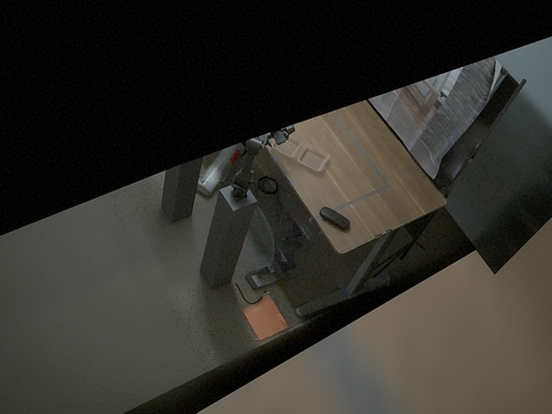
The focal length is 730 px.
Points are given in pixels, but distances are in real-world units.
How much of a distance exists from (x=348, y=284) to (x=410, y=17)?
2559 millimetres

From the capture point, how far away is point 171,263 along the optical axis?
4319 mm

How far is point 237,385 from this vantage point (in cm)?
399.7

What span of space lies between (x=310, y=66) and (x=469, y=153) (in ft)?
6.311

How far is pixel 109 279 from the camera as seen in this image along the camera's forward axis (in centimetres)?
418.5

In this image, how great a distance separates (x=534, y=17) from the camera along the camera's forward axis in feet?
7.457

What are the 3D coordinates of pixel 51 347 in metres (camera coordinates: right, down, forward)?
(-1.207, 0.755, 3.902)

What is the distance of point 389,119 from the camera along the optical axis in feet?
13.049

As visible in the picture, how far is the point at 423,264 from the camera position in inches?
184.39

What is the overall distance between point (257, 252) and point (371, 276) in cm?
73.3

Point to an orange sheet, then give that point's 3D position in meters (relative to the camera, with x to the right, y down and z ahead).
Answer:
(261,320), at (-0.087, 0.660, 4.232)

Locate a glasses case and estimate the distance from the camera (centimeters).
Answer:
(340, 223), 361.4 centimeters

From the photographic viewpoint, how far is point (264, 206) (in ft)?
15.340

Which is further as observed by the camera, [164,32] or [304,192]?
[304,192]

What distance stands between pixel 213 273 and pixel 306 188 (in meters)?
0.813

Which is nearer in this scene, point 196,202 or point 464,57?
point 464,57

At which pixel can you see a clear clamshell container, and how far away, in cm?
(298, 148), 382.2 cm

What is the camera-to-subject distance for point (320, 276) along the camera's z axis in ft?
14.693

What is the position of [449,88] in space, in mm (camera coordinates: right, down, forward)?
(841, -575, 3525)

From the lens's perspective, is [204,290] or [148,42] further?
[204,290]
